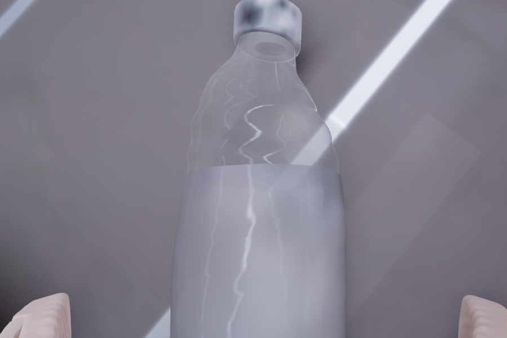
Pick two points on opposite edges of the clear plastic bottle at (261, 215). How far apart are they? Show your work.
Real span ≈ 6.1 cm
Edges: (178, 215), (345, 215)
Span in the image = 345 - 178 = 167 px
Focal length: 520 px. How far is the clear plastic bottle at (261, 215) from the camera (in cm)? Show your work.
Depth = focal length × real span / span in the image = 520 × 6.1 / 167 = 19.0 cm
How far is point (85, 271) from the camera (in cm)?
24.3
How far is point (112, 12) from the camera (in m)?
0.279
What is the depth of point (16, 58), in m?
0.281
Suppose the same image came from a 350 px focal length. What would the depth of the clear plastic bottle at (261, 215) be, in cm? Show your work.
Depth = focal length × real span / span in the image = 350 × 6.1 / 167 = 12.8 cm
